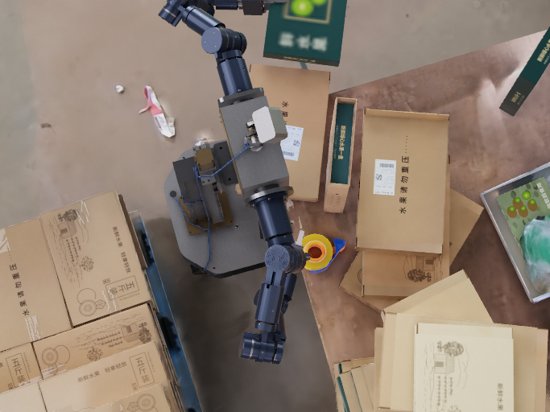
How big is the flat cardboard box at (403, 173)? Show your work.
True size ≈ 53.1 cm
Edges: (398, 254), (407, 111)
Size in the image = √((407 - 398)² + (254 - 111)²) = 143 px
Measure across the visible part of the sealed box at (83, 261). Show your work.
True size ≈ 32.4 cm
Edges: (56, 270), (134, 245)
Size in the image = √((134 - 56)² + (270 - 245)²) = 82 px
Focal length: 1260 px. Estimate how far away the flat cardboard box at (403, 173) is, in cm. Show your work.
Distance from the camera = focal length · true size / size in the image = 1260 · 53.1 / 143 = 467.9 cm
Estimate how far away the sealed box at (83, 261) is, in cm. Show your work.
Distance from the camera = focal length · true size / size in the image = 1260 · 32.4 / 82 = 497.9 cm
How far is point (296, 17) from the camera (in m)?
4.845
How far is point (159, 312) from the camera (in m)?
5.296
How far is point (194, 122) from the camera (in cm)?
565.6
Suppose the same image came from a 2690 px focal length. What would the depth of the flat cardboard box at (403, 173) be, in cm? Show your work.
Distance from the camera = focal length · true size / size in the image = 2690 · 53.1 / 143 = 998.9 cm
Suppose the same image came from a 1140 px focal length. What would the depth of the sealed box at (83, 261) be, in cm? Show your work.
Distance from the camera = focal length · true size / size in the image = 1140 · 32.4 / 82 = 450.4 cm
